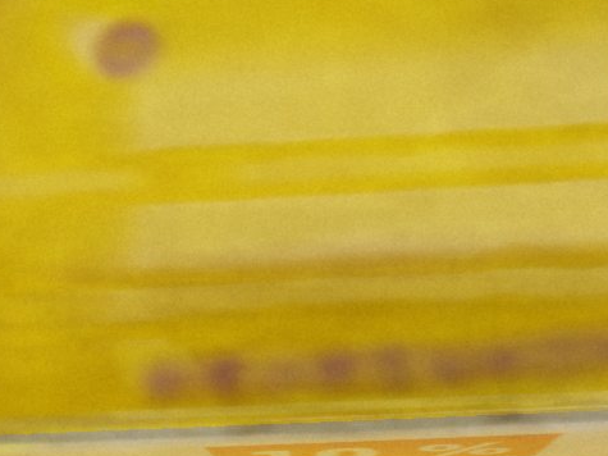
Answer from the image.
Tell me how far it is between the spot at pixel x=401, y=447 and the spot at pixel x=400, y=21.
A. 5.5 cm
B. 3.1 cm
C. 9.8 cm
B
Report the depth value at the spot at pixel x=348, y=49.
A. 3.6 cm
B. 2.0 cm
C. 6.3 cm
D. 11.2 cm
C
Is the gap between the camera and the spot at pixel x=329, y=254 smaller than 4 cm?
A. Yes
B. No
B
I want to know how far the spot at pixel x=420, y=104 is from the camera.
A. 6.1 cm
B. 10.7 cm
A
Can you measure the spot at pixel x=199, y=82 to the spot at pixel x=152, y=167?
0.8 cm
Quick one: depth of the spot at pixel x=152, y=167?
A. 6.0 cm
B. 3.5 cm
C. 2.0 cm
A
Distance of the spot at pixel x=348, y=49 relative to the spot at pixel x=329, y=254?
A. 1.6 cm
B. 3.5 cm
A
